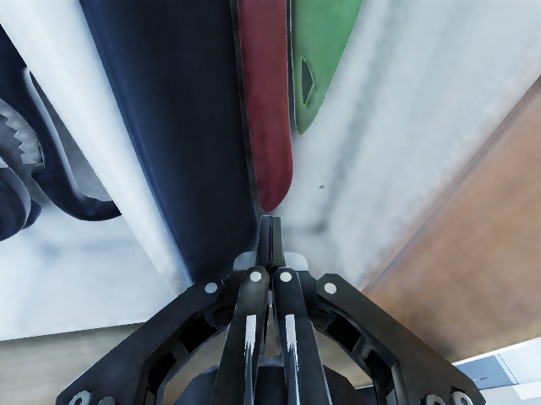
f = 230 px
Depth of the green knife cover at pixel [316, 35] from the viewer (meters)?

The camera is 0.074 m from the green knife cover at pixel [316, 35].

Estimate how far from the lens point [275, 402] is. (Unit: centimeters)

Roughly 6.9 cm from the viewpoint.

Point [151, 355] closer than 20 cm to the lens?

yes

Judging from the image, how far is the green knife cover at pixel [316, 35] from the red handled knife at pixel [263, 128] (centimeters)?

About 3.4 cm apart.

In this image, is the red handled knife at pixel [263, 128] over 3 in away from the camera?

yes

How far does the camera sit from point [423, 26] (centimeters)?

I'd estimate 6.9 cm.

